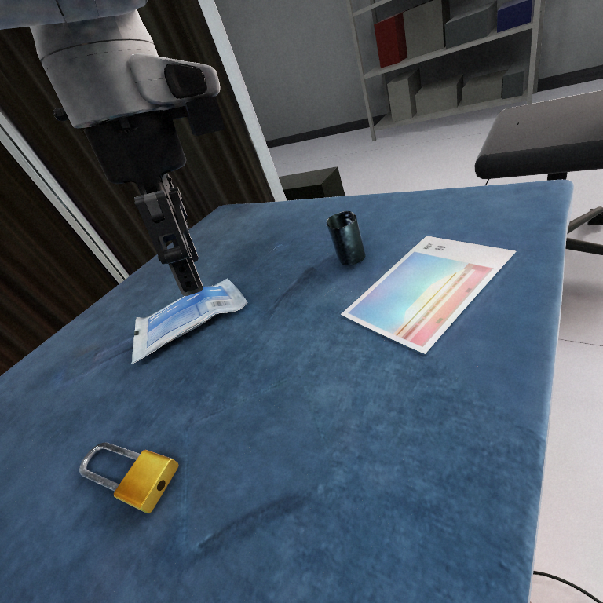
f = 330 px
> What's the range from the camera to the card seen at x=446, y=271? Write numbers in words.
three hundred thirteen millimetres
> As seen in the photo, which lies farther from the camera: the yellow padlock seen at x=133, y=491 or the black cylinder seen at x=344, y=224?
the black cylinder
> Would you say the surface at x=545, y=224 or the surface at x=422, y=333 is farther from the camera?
the surface at x=545, y=224
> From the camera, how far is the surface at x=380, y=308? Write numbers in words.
three hundred five millimetres
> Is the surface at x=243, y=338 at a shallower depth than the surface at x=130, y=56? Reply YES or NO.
NO
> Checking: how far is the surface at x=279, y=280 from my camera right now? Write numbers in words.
four hundred two millimetres
